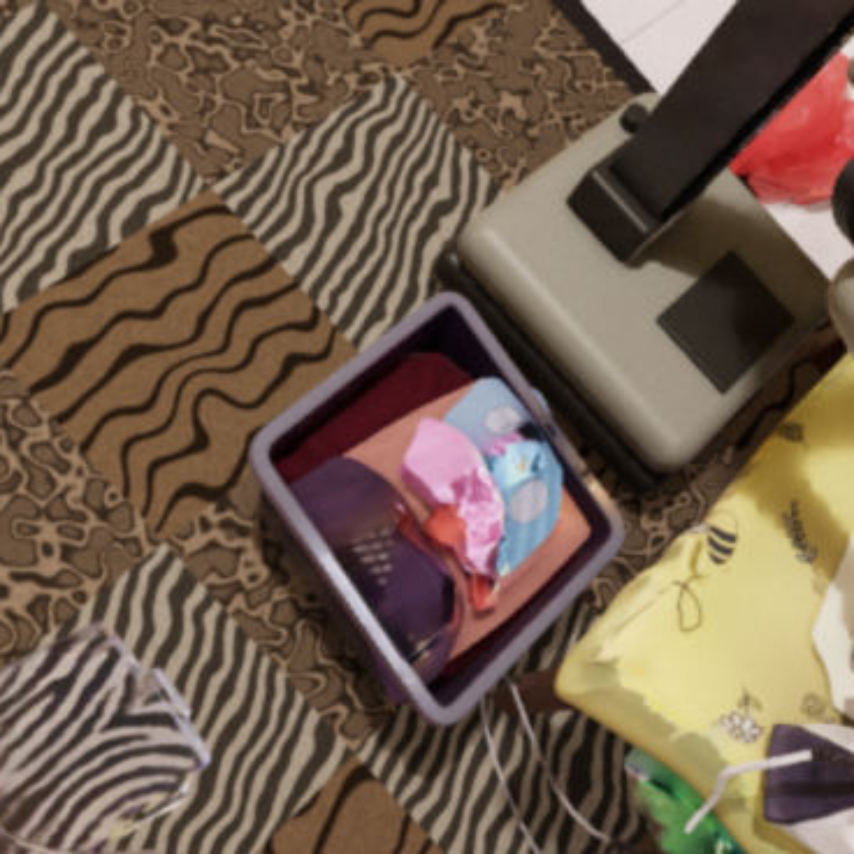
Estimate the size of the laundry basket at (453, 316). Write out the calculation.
Physical span ~ 41.0 cm
Opposite edges: (335, 371), (531, 645)
Span in the image = sqrt((531 - 335)**2 + (645 - 371)**2) = 337 px
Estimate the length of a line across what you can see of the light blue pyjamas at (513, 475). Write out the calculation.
Physical span ~ 22.9 cm
Opposite edges: (479, 380), (538, 545)
Span in the image = sqrt((538 - 479)**2 + (545 - 380)**2) = 175 px
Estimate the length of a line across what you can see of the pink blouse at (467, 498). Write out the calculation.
Physical span ~ 16.3 cm
Opposite edges: (415, 436), (500, 537)
Span in the image = sqrt((500 - 415)**2 + (537 - 436)**2) = 132 px
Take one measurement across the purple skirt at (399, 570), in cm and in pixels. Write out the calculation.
Physical span ~ 27.2 cm
Opposite edges: (324, 462), (452, 647)
Span in the image = sqrt((452 - 324)**2 + (647 - 462)**2) = 225 px
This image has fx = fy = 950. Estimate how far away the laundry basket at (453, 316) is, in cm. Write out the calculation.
Distance = focal length * physical span / span in the image = 950 * 41.0 / 337 = 115.6 cm
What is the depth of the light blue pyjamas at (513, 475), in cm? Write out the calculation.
Distance = focal length * physical span / span in the image = 950 * 22.9 / 175 = 124.3 cm
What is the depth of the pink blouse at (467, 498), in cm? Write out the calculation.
Distance = focal length * physical span / span in the image = 950 * 16.3 / 132 = 117.3 cm
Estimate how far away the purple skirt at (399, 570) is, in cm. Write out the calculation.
Distance = focal length * physical span / span in the image = 950 * 27.2 / 225 = 114.8 cm
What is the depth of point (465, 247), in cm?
135.9
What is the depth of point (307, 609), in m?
1.298
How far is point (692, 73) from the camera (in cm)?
113.1
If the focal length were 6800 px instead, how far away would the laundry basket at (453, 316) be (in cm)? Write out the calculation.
Distance = focal length * physical span / span in the image = 6800 * 41.0 / 337 = 827.3 cm
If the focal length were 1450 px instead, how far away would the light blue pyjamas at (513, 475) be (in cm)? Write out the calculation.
Distance = focal length * physical span / span in the image = 1450 * 22.9 / 175 = 189.7 cm
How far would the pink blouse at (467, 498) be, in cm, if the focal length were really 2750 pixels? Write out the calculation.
Distance = focal length * physical span / span in the image = 2750 * 16.3 / 132 = 339.6 cm
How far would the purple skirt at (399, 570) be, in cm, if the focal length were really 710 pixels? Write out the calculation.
Distance = focal length * physical span / span in the image = 710 * 27.2 / 225 = 85.8 cm
